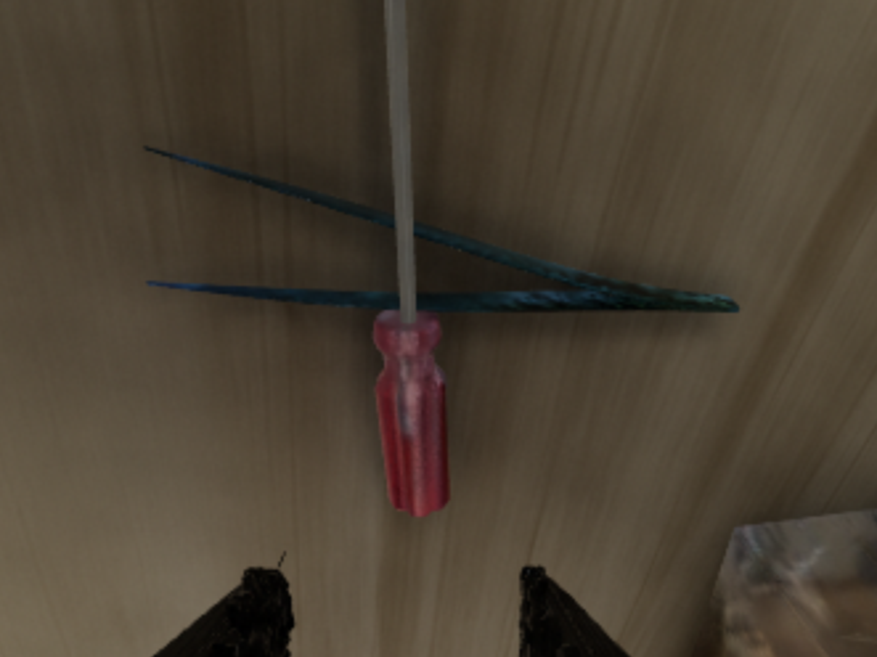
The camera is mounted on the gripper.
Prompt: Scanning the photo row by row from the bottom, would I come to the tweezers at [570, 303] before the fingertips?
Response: no

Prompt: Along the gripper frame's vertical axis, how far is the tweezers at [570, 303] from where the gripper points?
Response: up by 0.032 m

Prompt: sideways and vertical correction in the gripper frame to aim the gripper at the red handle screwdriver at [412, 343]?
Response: right by 0.001 m, up by 0.029 m

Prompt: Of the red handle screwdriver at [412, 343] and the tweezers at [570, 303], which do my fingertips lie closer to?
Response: the red handle screwdriver

